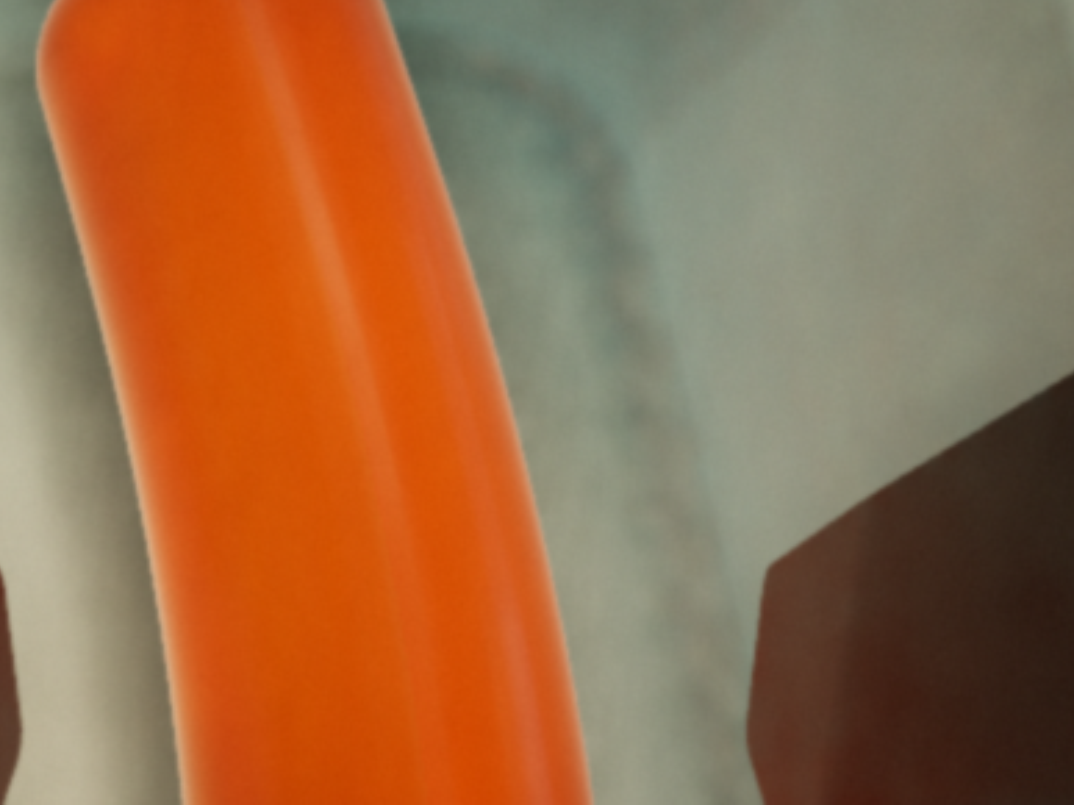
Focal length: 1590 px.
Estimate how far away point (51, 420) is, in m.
0.124
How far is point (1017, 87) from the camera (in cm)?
9.0
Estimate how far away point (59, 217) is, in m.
0.129
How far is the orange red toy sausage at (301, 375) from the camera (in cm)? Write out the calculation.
Real size ≈ 2.6 cm
Opposite edges: (119, 412), (490, 337)
Apparent size = √((490 − 119)² + (412 − 337)²) = 379 px
Distance = focal length × real size / apparent size = 1590 × 2.6 / 379 = 10.9 cm
